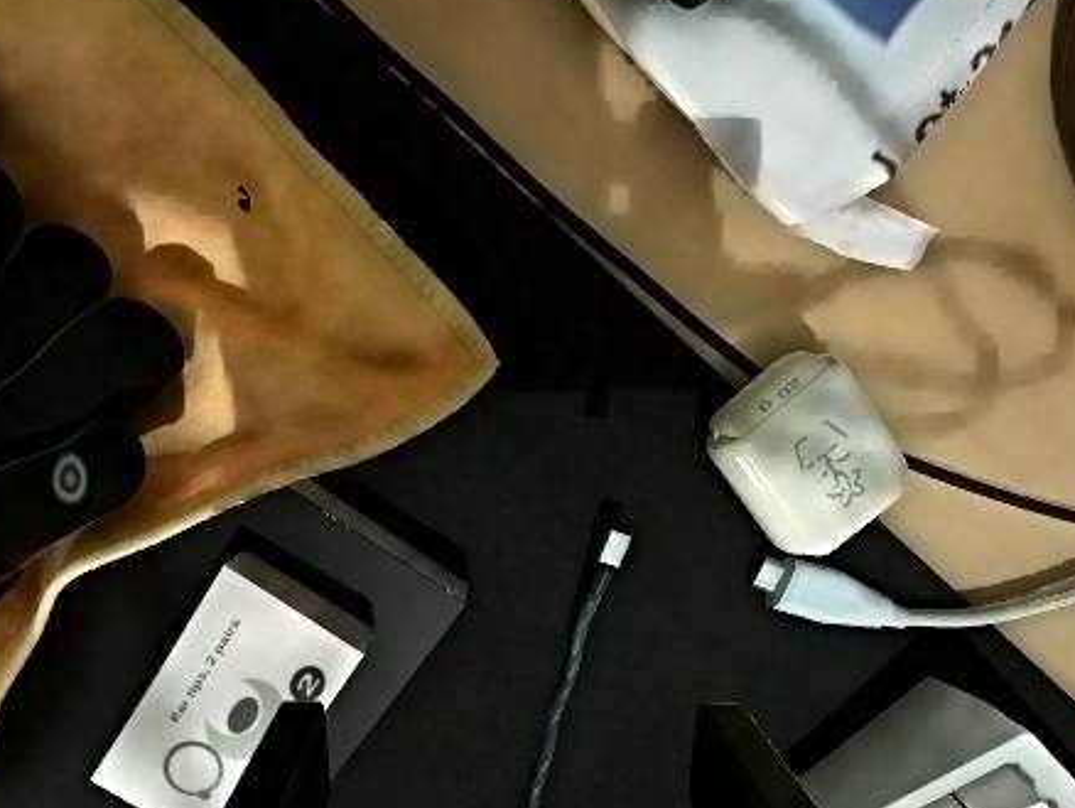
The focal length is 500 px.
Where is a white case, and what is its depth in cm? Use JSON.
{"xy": [816, 421], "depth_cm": 15.0}
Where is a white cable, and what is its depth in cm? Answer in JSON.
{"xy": [801, 583], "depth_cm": 17.4}
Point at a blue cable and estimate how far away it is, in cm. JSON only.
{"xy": [609, 543], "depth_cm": 16.6}
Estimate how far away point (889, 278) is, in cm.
16.7
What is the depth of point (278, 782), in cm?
7.0
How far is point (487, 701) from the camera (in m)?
0.191
